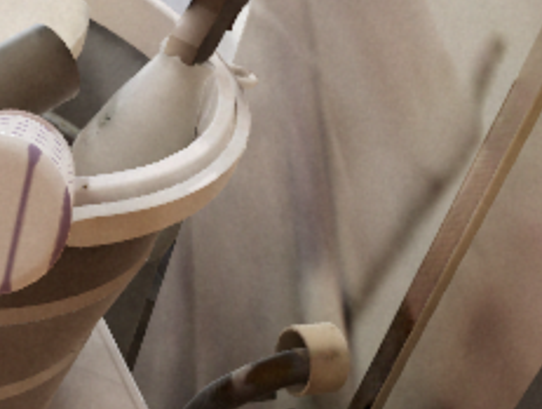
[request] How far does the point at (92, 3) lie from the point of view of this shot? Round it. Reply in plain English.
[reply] Its depth is about 24 inches.
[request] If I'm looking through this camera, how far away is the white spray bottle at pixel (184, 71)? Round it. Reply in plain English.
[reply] It's about 20 inches away.
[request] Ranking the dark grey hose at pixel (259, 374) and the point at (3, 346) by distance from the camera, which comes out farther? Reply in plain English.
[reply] The more distant is the dark grey hose at pixel (259, 374).
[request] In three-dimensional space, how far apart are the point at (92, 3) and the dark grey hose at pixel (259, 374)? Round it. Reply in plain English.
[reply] The distance is about 11 inches.
